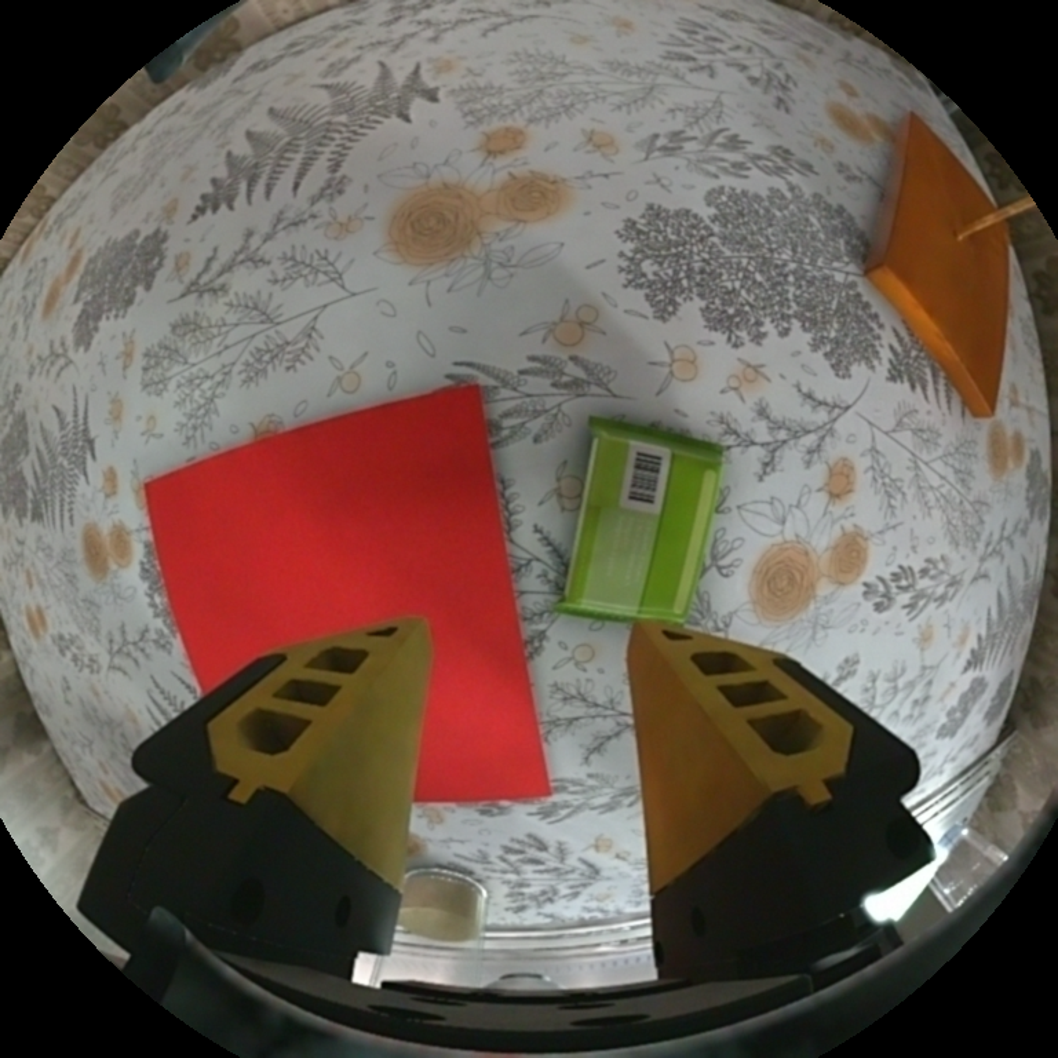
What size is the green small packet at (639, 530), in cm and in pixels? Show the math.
True size ≈ 7.6 cm
Endpoints: (622, 622), (658, 429)
Size in pixels = √((658 − 622)² + (622 − 429)²) = 196 px
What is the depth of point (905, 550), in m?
0.159
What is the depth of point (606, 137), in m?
0.130
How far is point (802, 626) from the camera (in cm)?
16.6
